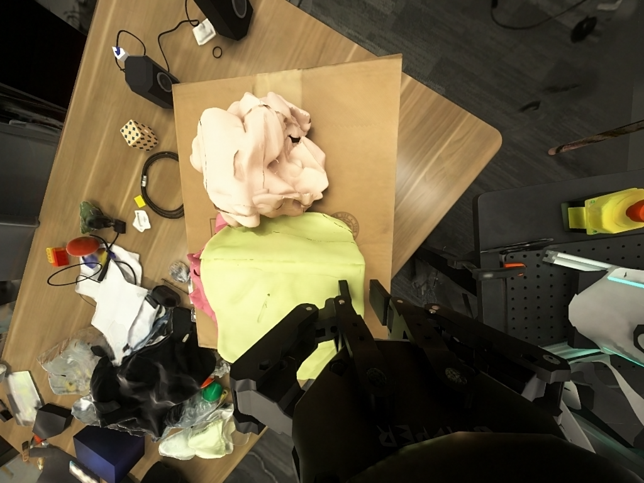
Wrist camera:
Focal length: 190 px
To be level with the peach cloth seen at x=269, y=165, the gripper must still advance 0.092 m.
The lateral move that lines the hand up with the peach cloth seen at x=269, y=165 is 0.099 m left.
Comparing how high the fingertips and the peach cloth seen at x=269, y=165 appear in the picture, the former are lower.
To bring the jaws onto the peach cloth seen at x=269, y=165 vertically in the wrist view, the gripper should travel 0.126 m up.
